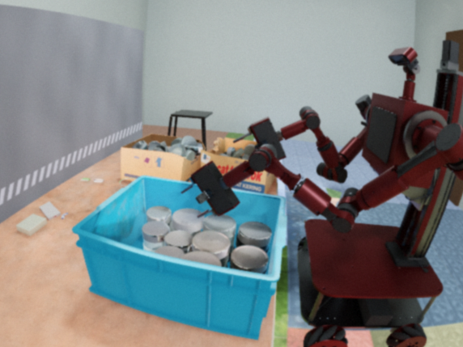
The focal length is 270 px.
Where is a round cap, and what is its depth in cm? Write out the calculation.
Pixel: (209, 243)
Endpoints: (193, 237), (229, 248)
Apparent size = sqrt((229 - 193)**2 + (248 - 237)**2) = 38 px
Actual size ~ 11.6 cm
Depth = focal length * actual size / apparent size = 270 * 11.6 / 38 = 82.4 cm
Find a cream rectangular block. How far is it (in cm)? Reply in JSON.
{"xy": [36, 225], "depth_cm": 97.0}
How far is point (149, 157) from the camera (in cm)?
145.9
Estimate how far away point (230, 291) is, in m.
0.593
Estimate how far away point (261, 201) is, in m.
0.931
